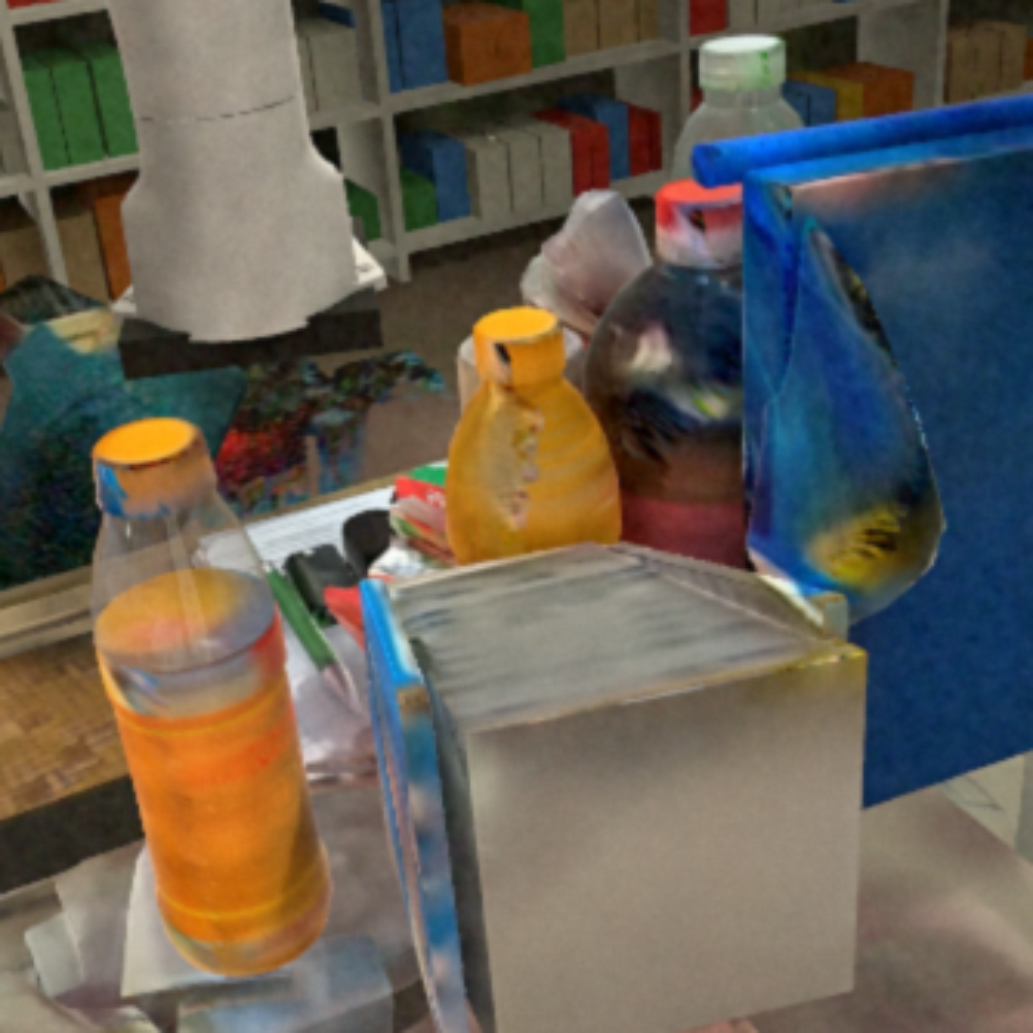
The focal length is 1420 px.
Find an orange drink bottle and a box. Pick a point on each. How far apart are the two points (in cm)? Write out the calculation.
Orange drink bottle: at (162, 595), depth ≈ 45.0 cm
Box: at (582, 700), depth ≈ 42.0 cm
Offset in the image plane ≈ 13.2 cm
Depth offset = 45.0 − 42.0 = 3.0 cm
Straight-line distance = √(offset in the image plane² + depth offset²) = √(13.2² + 3.0²) = 13.5 cm
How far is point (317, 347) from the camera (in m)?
0.925
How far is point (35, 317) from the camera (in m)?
1.731
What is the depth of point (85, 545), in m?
1.727
